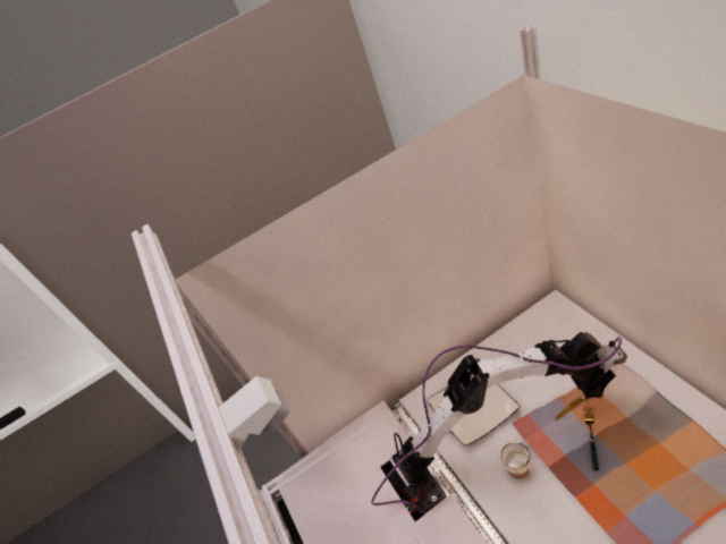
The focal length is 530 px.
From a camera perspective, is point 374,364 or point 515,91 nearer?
point 515,91

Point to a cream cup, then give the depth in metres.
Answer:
[520, 464], 1.535 metres

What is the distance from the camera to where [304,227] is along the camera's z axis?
1342 mm

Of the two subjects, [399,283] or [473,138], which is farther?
[399,283]

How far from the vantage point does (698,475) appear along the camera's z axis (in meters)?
1.372

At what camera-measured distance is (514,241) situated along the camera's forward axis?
1.745 m

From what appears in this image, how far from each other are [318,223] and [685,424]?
3.761ft

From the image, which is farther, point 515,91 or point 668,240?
point 515,91

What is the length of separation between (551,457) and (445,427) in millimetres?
345

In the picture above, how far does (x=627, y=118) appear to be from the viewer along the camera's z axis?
47.20 inches

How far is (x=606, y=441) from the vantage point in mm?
1504

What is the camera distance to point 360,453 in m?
1.710

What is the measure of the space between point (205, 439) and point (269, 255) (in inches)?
27.78

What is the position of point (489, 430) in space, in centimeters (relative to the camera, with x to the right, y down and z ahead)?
(38.5, 48.2, 162.5)

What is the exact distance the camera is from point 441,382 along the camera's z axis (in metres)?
1.814

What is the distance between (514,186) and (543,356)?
0.533 meters

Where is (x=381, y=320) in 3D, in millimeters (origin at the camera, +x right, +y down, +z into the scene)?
(57, 148, 1633)

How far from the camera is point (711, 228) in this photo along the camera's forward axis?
1171mm
